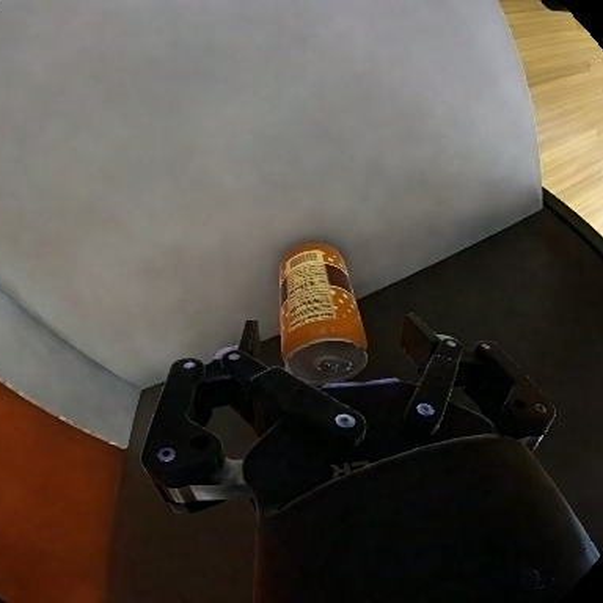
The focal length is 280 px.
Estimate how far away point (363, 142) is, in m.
0.171
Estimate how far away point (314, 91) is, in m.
0.147
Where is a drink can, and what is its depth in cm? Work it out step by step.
Location: (317, 285)
Endpoints: (281, 316), (359, 313)
Size in pixels = √((359 − 281)² + (316 − 313)²) = 78 px
Real size ≈ 5.2 cm
Distance = focal length × real size / size in pixels = 280 × 5.2 / 78 = 18.7 cm
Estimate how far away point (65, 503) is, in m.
0.228
